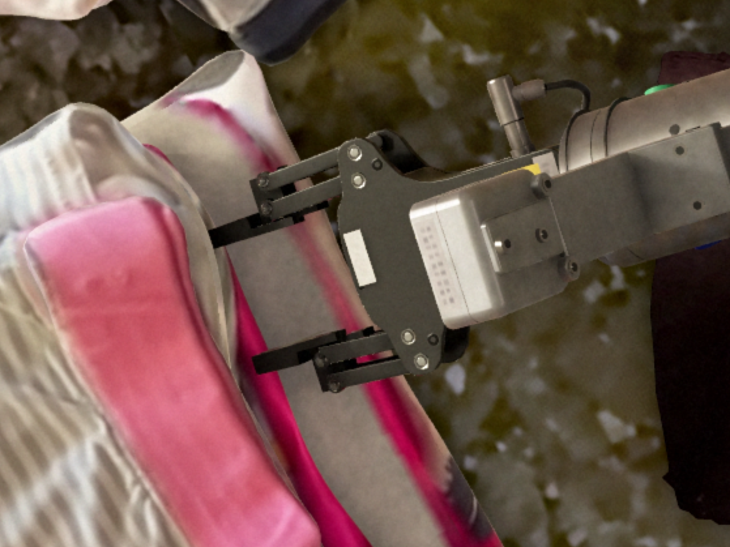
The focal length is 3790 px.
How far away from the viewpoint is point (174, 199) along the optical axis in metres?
1.393

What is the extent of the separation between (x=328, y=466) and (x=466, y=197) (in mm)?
258

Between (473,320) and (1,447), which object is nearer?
(473,320)

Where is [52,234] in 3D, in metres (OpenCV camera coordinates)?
(-0.114, -0.014, 1.384)

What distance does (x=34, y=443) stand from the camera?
1.380m

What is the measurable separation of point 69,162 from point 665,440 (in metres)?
0.274

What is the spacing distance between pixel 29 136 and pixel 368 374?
0.153 metres

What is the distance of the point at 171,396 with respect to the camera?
138.6cm

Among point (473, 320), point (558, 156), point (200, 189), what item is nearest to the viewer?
point (473, 320)

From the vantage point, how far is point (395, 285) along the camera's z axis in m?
1.385

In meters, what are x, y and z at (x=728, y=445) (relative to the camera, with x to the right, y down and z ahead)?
(0.142, 0.068, 1.487)

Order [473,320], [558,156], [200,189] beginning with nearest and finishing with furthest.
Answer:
1. [473,320]
2. [558,156]
3. [200,189]

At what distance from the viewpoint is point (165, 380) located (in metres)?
1.386

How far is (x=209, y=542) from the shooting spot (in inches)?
54.51

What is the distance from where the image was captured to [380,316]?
139.0cm

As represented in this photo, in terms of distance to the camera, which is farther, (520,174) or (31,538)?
(31,538)

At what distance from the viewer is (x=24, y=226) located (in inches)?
54.51

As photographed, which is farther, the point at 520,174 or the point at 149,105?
the point at 149,105

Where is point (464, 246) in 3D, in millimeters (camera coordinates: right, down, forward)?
(32, -9, 1216)

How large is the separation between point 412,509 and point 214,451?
10.2 centimetres

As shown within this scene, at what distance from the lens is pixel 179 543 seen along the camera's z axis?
1384 millimetres

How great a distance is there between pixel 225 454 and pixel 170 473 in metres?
0.021
